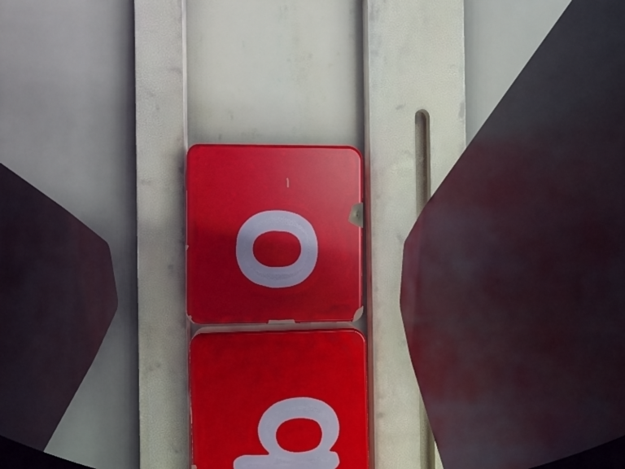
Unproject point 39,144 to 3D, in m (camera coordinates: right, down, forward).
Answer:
(-0.052, -0.017, 0.129)

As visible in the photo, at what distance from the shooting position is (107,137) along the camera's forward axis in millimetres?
130

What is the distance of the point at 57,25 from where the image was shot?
0.424 feet

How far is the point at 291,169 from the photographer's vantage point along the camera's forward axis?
0.121 meters

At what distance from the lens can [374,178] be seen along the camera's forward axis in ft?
0.415

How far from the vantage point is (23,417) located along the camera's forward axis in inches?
2.98

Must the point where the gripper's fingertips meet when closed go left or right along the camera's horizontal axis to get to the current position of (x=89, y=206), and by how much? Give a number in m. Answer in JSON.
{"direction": "left", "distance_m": 0.034}

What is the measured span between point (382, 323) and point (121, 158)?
0.059 metres

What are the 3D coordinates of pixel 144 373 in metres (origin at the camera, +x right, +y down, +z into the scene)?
(-0.030, 0.025, 0.122)

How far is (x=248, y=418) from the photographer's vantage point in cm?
11.9

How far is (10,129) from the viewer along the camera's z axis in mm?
128

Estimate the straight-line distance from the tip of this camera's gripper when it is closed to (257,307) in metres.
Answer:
0.015

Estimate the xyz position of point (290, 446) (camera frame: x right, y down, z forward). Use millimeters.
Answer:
(-4, 38, 120)

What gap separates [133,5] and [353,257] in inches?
2.55

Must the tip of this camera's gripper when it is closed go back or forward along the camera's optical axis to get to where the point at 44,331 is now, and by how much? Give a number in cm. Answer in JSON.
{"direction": "back", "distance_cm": 2.6}

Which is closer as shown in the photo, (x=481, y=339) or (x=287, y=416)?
(x=481, y=339)

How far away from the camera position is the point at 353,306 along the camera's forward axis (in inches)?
4.78

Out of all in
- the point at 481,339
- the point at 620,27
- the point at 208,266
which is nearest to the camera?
the point at 620,27

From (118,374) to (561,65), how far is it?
10.8 centimetres

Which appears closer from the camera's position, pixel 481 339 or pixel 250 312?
pixel 481 339

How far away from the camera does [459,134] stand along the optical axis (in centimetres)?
12.8

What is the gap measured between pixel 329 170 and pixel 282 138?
1.4cm

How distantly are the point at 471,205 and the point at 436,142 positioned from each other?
6.5 cm

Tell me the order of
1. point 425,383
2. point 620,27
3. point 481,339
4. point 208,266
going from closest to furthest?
1. point 620,27
2. point 481,339
3. point 425,383
4. point 208,266

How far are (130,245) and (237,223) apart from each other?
0.96 inches

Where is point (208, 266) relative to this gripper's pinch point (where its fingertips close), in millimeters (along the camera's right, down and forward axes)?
(-10, 0, 13)

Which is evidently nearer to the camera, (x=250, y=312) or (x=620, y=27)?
(x=620, y=27)
